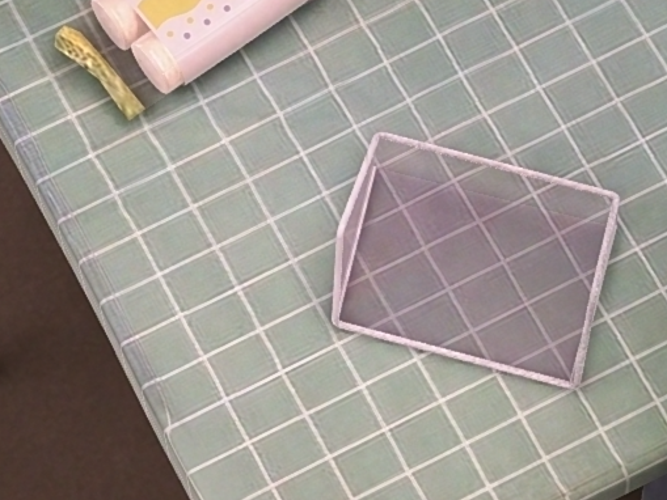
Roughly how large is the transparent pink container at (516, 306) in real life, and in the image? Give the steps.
Actual size: about 20.4 cm
Opposite edges: (339, 224), (599, 292)
Apparent size = sqrt((599 - 339)^2 + (292 - 224)^2) = 269 px
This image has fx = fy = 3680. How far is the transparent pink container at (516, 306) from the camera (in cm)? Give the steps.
Depth = focal length * actual size / apparent size = 3680 * 20.4 / 269 = 279.1 cm
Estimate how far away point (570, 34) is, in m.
2.857
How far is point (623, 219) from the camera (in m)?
2.793
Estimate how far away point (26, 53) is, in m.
2.875
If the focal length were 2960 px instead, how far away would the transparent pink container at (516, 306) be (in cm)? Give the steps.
Depth = focal length * actual size / apparent size = 2960 * 20.4 / 269 = 224.5 cm
